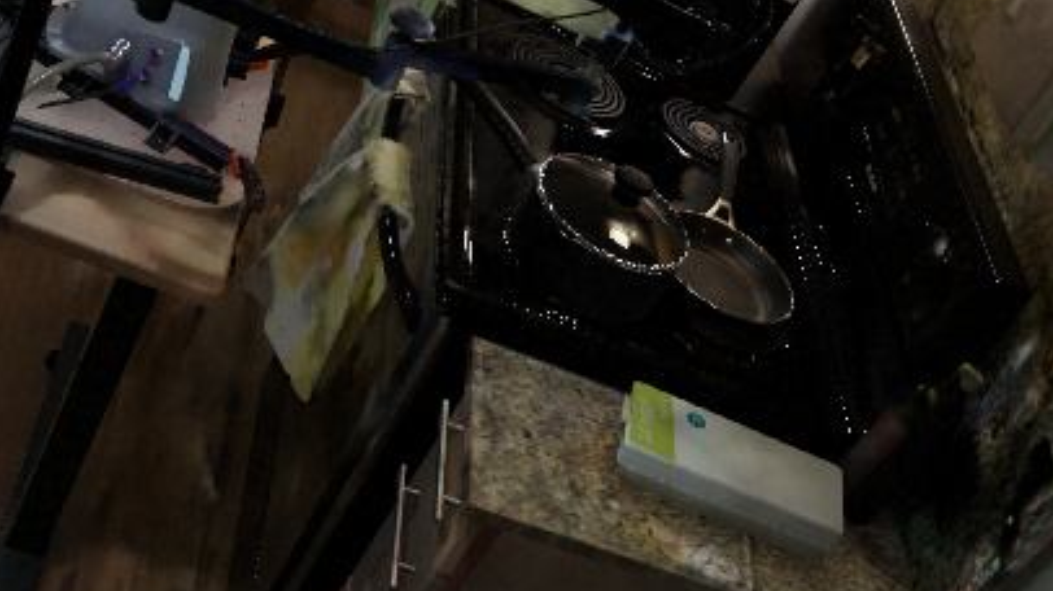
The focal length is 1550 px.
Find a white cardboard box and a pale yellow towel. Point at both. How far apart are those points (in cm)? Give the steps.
White cardboard box: pixel (662, 431), depth: about 178.3 cm
Pale yellow towel: pixel (328, 268), depth: about 204.1 cm
Offset across the image: about 47.9 cm
Depth offset = 204.1 - 178.3 = 25.8 cm
Distance = sqrt(offset across the image^2 + depth offset^2) = sqrt(47.9^2 + 25.8^2) = 54.4 cm
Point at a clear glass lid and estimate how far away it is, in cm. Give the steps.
Location: (603, 219)
Opposite edges: (539, 173), (687, 246)
Apparent size = sqrt((687 - 539)^2 + (246 - 173)^2) = 165 px
Actual size: about 20.1 cm
Distance = focal length * actual size / apparent size = 1550 * 20.1 / 165 = 188.8 cm
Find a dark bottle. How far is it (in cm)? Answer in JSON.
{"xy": [901, 465], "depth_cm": 188.6}
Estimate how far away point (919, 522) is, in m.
1.962
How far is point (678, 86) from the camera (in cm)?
247.6
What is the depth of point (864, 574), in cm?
189.6
